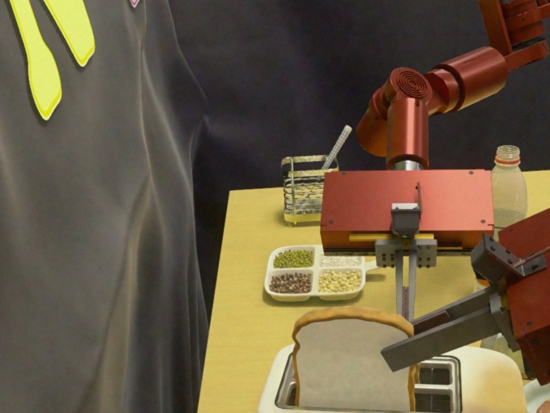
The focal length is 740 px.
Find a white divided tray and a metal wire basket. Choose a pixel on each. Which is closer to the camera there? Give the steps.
White divided tray: at (314, 285), depth ~ 106.8 cm
Metal wire basket: at (313, 212), depth ~ 131.1 cm
Comparison: 106.8 < 131.1
Answer: white divided tray
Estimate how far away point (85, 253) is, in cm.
69.6
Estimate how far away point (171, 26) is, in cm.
162.5
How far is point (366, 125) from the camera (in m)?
0.85
